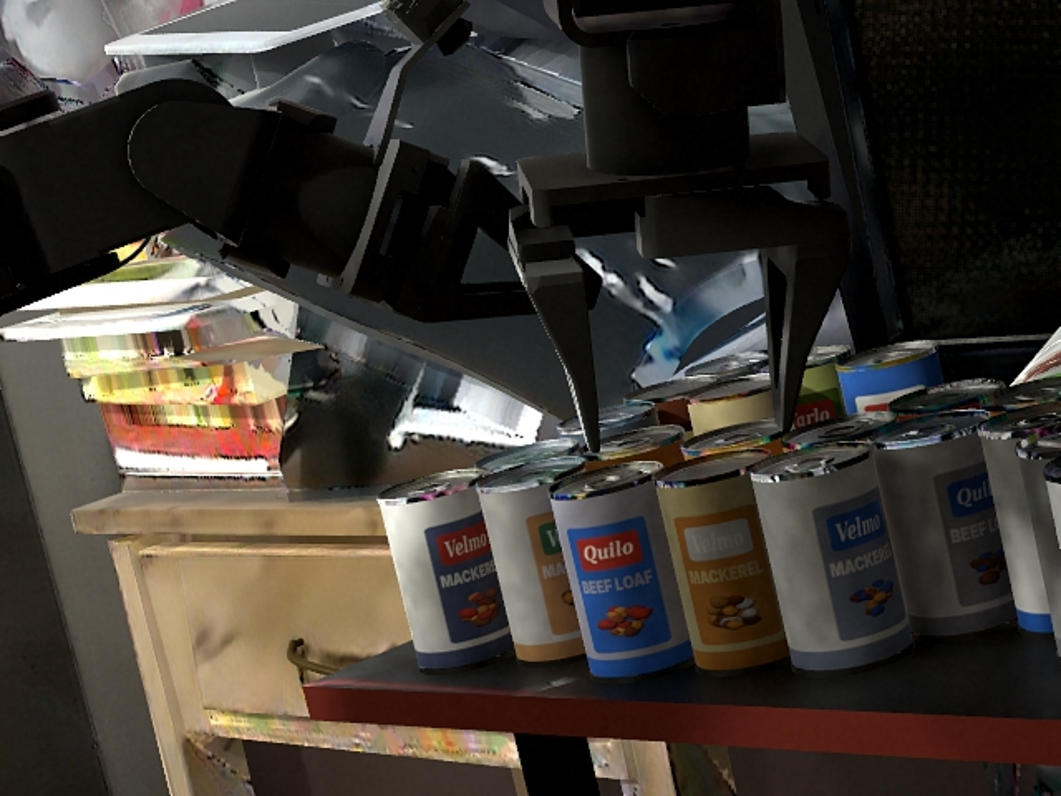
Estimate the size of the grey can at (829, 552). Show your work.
Physical size ≈ 10.2 cm
Endpoints: (807, 446), (856, 673)
Apparent size = √((856 - 807)² + (673 - 446)²) = 232 px
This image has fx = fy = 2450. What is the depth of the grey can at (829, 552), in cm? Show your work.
Distance = focal length × physical size / apparent size = 2450 × 10.2 / 232 = 107.7 cm
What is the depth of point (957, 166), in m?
1.24
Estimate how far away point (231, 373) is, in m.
1.65
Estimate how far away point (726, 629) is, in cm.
105.2
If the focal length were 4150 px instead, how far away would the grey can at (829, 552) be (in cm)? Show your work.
Distance = focal length × physical size / apparent size = 4150 × 10.2 / 232 = 182.5 cm
